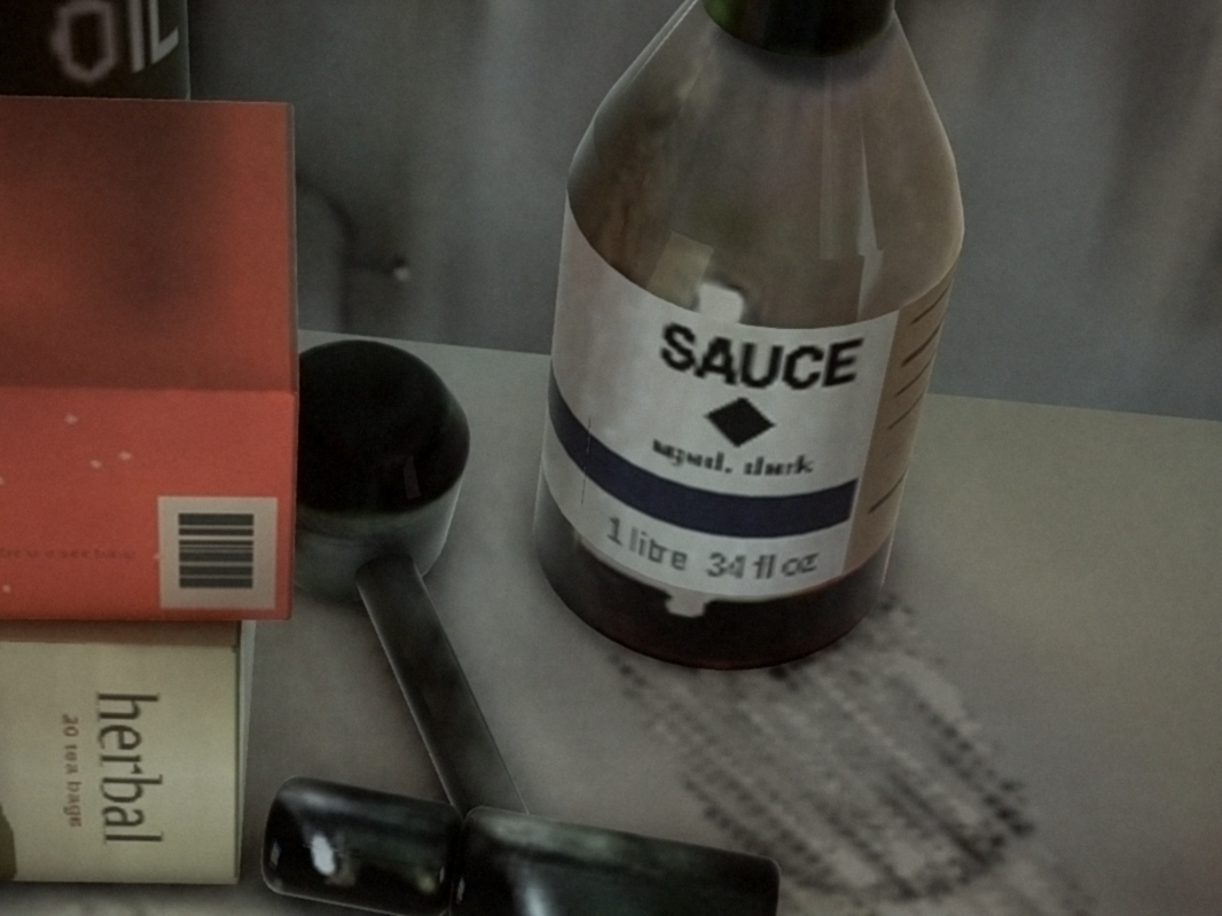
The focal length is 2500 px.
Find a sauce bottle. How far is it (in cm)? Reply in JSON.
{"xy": [800, 162], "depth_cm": 55.5}
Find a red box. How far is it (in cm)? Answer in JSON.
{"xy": [174, 257], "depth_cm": 52.4}
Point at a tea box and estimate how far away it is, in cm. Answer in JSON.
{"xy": [158, 745], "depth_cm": 55.6}
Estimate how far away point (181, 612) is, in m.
0.537
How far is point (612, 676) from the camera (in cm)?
64.4
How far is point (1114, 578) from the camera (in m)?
0.677
